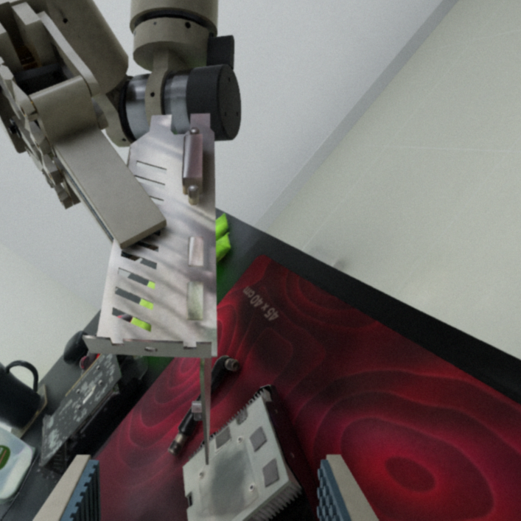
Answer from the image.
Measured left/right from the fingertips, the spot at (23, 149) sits 10.7 cm to the left.
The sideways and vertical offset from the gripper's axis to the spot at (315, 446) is 7.4 cm to the right and 10.1 cm down.
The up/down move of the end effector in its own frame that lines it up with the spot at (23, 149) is 11.1 cm up.
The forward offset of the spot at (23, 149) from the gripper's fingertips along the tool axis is 12.8 cm.
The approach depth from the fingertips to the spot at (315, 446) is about 19.2 cm.
